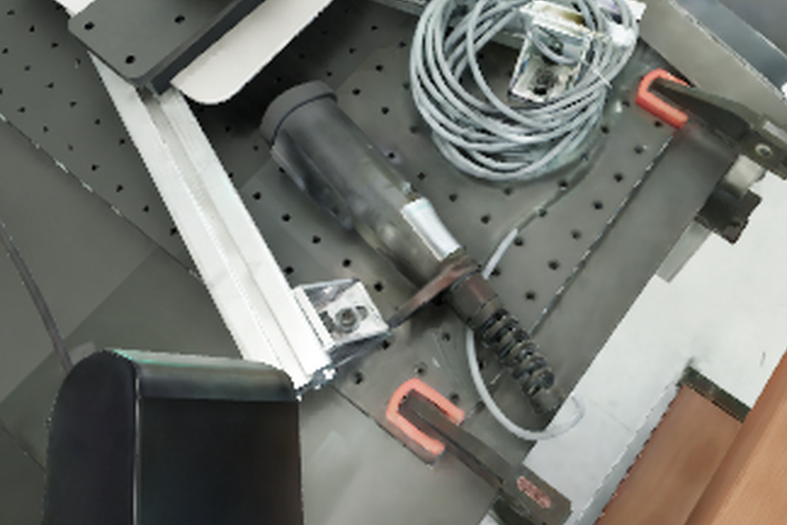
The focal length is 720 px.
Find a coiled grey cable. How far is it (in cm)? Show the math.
Position in the image: (489, 120)
Edges: (411, 72), (616, 72)
Span in pixels = 616 − 411 = 205 px
Real span ≈ 13.1 cm
Distance from the camera = focal length × real span / span in pixels = 720 × 13.1 / 205 = 46.0 cm
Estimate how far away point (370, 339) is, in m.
0.407
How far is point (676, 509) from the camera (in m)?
1.006
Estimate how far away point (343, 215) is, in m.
0.425
